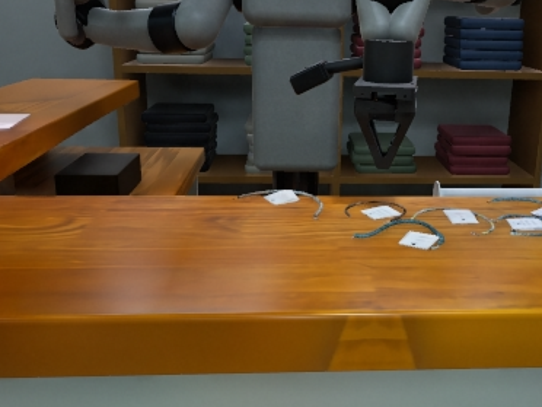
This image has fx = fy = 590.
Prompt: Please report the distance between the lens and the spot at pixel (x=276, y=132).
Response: 114.5 cm

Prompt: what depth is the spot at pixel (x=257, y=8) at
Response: 104.5 cm

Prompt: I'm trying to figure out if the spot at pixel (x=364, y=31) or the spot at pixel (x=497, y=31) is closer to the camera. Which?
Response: the spot at pixel (x=364, y=31)

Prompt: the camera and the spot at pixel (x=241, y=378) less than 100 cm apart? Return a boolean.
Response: true

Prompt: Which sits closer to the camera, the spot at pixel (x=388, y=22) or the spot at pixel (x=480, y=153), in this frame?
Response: the spot at pixel (x=388, y=22)

